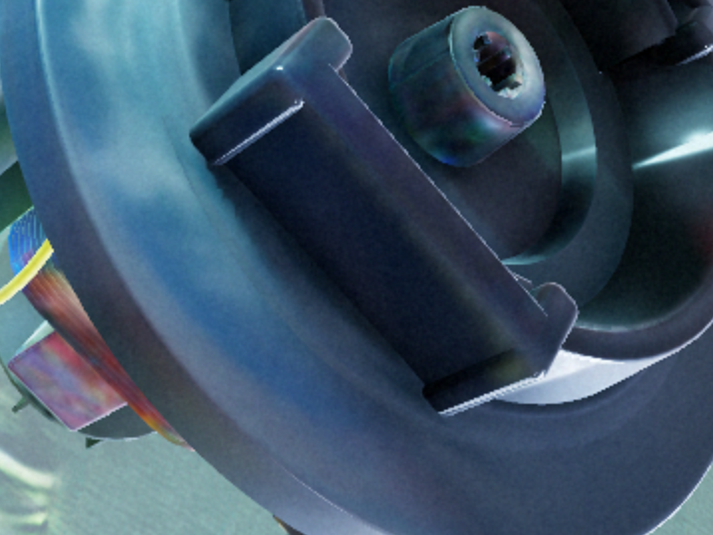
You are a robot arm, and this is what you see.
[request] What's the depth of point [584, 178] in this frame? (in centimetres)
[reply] 27.5 cm
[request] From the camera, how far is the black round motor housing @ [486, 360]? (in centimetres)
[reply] 21.1 cm
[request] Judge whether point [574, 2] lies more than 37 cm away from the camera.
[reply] no
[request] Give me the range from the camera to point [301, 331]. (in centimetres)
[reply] 21.1 cm
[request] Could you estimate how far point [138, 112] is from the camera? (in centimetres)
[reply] 20.7 cm
